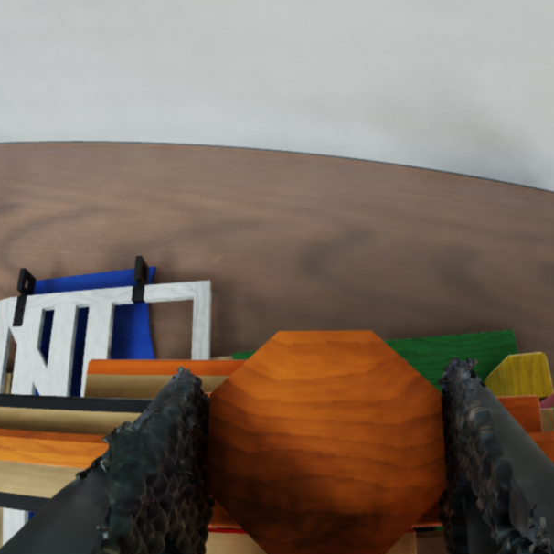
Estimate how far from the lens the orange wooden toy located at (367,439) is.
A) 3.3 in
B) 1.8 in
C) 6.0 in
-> A
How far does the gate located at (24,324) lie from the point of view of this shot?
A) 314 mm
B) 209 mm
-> A
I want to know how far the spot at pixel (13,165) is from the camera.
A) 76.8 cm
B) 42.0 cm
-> B
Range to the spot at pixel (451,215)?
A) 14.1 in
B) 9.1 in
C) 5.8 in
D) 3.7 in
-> A
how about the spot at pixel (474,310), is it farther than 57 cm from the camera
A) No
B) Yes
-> A
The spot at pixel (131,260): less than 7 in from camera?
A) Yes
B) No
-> B
